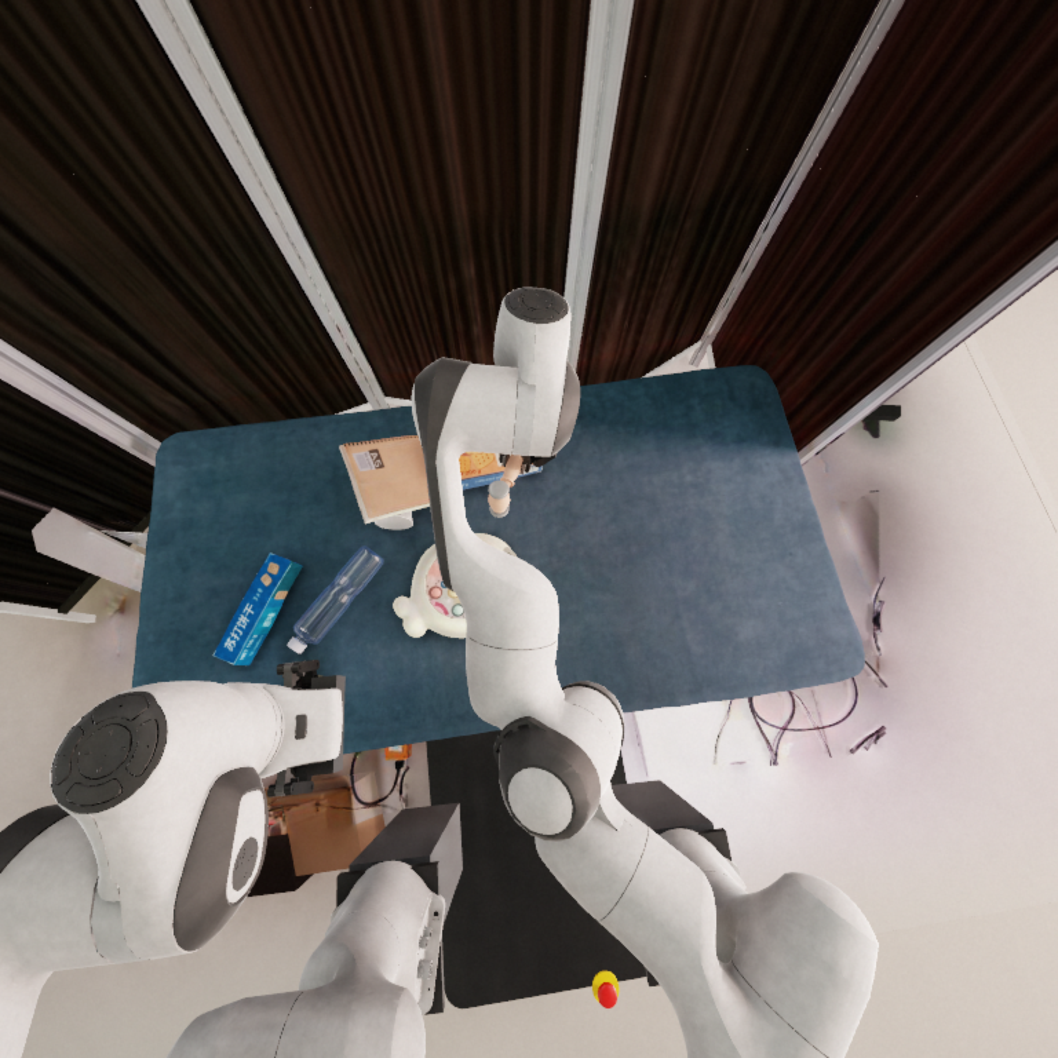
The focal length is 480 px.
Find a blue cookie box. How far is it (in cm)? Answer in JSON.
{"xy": [237, 646], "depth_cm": 89.3}
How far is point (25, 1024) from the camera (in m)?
0.309
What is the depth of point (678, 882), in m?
0.504
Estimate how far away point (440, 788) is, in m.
1.363
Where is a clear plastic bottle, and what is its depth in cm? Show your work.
Location: (351, 587)
Edge pixels: (300, 641), (373, 552)
Size in pixels = √((373 - 300)² + (641 - 552)²) = 115 px
Physical size ≈ 21.1 cm
Depth = focal length · physical size / size in pixels = 480 · 21.1 / 115 = 88.1 cm
